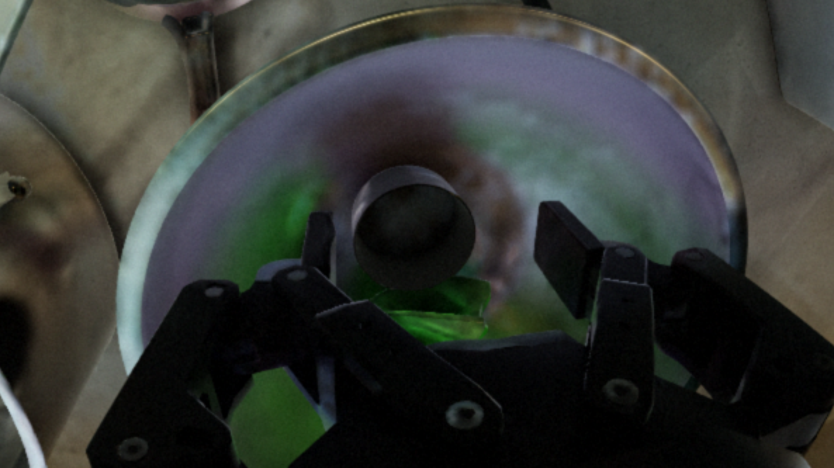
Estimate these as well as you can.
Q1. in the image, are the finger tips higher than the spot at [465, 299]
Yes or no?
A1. Yes.

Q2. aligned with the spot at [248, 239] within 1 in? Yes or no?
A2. no

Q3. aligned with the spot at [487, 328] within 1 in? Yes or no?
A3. no

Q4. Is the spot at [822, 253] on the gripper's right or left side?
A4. The spot at [822, 253]? right.

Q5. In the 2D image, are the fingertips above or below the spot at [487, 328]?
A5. In the 2D image, the fingertips are above the spot at [487, 328].

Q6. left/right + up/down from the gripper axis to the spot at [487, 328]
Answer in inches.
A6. Move the gripper 1.3 in right and 2.5 in down.

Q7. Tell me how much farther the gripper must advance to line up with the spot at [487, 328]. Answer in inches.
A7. 1.0 in or so.

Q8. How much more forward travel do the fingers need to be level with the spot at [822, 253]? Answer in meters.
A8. The spot at [822, 253] is 0.040 m ahead.

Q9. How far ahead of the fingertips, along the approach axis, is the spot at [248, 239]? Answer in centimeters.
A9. Estimated 1.9 cm.

